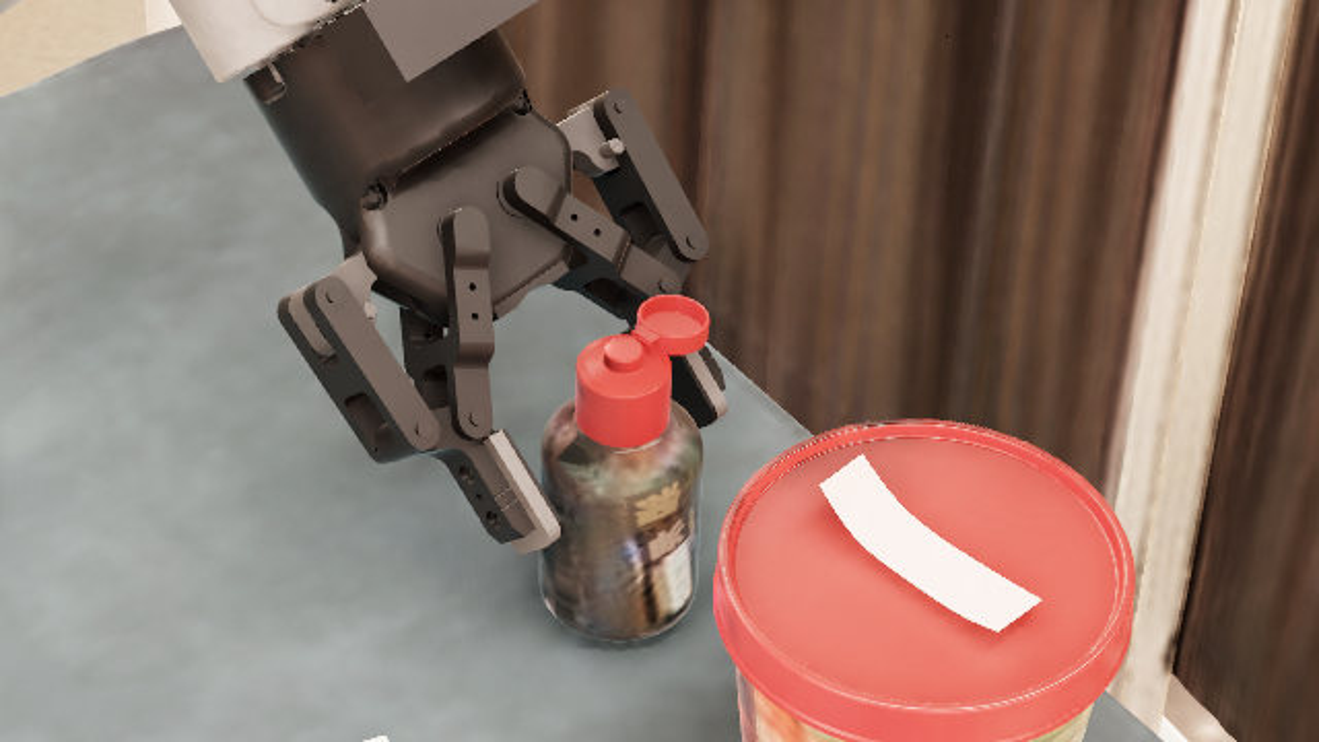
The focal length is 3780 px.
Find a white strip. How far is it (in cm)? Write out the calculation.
Pixel: (893, 524)
Opposite edges: (832, 475), (1011, 622)
Apparent span = sqrt((1011 - 832)**2 + (622 - 475)**2) = 232 px
Actual span ~ 6.7 cm
Depth = focal length * actual span / apparent span = 3780 * 6.7 / 232 = 109.2 cm
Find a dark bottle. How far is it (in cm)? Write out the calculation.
Pixel: (615, 460)
Opposite edges: (540, 464), (702, 471)
Apparent span = sqrt((702 - 540)**2 + (471 - 464)**2) = 162 px
Actual span ~ 5.0 cm
Depth = focal length * actual span / apparent span = 3780 * 5.0 / 162 = 116.7 cm
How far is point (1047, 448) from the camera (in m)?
1.878
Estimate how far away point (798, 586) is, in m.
1.033
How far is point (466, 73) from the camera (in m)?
1.117
